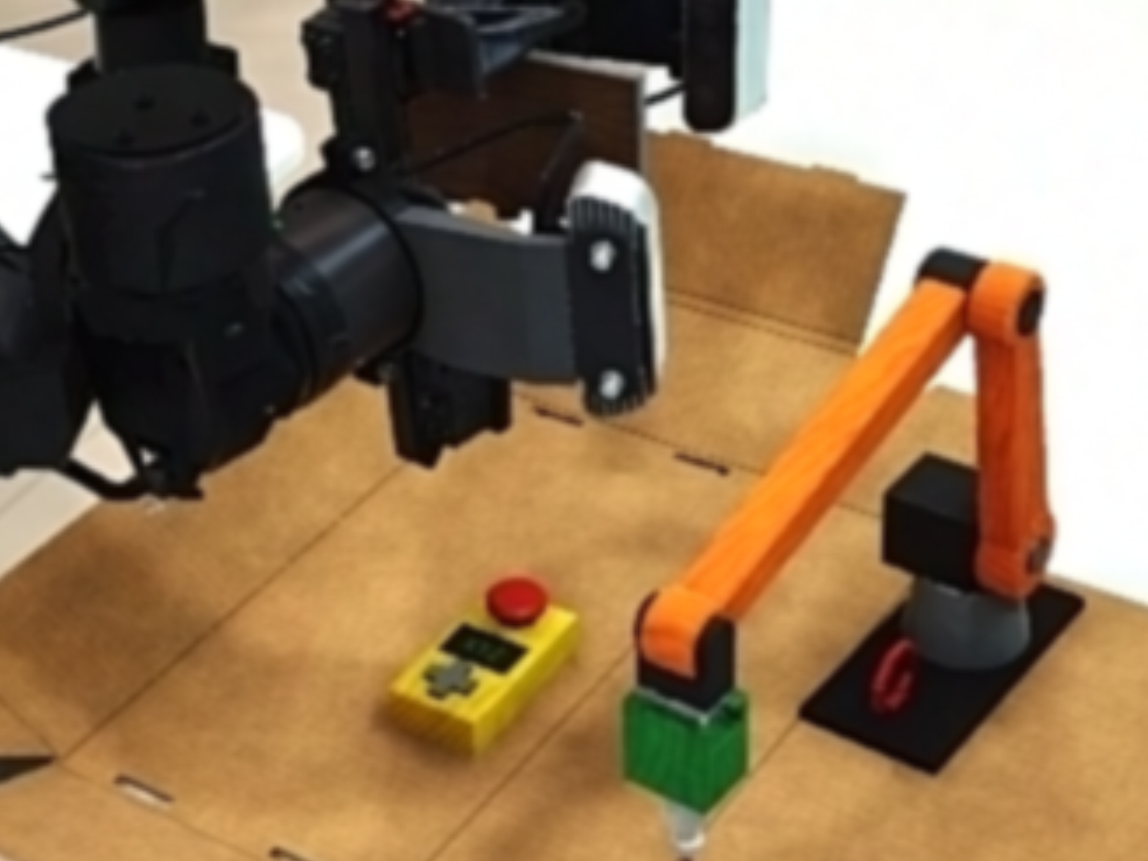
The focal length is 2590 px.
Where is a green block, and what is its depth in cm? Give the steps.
Position in the image: (694, 768)
Opposite edges: (623, 780), (741, 780)
Apparent size = 741 - 623 = 118 px
True size: about 3.6 cm
Distance = focal length * true size / apparent size = 2590 * 3.6 / 118 = 79.0 cm
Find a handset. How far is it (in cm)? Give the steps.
Position in the image: (498, 652)
Opposite edges: (420, 734), (549, 605)
Apparent size = sqrt((549 - 420)^2 + (734 - 605)^2) = 182 px
True size: about 6.9 cm
Distance = focal length * true size / apparent size = 2590 * 6.9 / 182 = 98.2 cm
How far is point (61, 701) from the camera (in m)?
0.955
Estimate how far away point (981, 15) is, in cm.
141.3
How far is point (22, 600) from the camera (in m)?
0.978
